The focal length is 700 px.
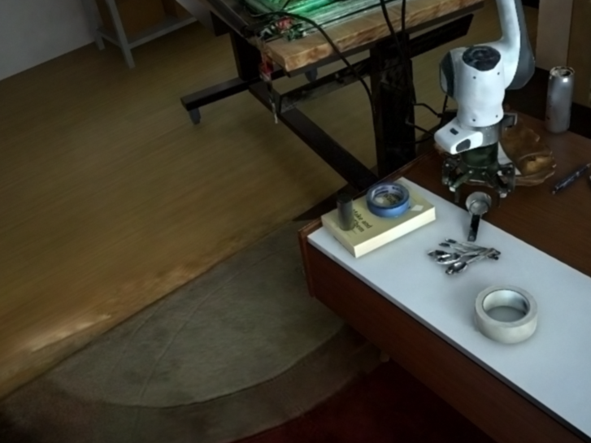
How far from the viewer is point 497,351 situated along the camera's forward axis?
1.239 meters

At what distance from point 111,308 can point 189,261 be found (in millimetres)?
279

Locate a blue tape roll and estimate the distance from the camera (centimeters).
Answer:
[395,188], 156.4 centimeters

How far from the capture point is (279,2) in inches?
70.43

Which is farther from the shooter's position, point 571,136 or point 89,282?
point 89,282

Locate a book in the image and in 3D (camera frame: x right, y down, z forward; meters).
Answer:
(372, 237), at (0.162, 0.034, 1.478)

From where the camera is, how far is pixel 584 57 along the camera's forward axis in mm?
2081

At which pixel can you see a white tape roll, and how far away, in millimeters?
[521,298], 1282 millimeters

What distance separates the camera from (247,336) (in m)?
1.899

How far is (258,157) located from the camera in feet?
8.585

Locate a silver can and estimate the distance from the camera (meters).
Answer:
(558, 96), 1.661 meters

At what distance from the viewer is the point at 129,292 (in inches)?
84.08

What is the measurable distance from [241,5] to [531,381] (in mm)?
1206

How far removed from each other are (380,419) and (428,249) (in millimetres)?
441

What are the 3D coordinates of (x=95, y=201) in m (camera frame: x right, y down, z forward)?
(-0.728, -0.074, 2.552)

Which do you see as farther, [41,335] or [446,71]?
[41,335]

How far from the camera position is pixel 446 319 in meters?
1.313

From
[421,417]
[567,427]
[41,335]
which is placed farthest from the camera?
[41,335]

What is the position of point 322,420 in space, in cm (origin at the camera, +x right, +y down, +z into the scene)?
(6.3, 46.9, 165.6)

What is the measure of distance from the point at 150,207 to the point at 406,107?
1.045 metres

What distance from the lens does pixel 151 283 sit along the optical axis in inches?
84.75
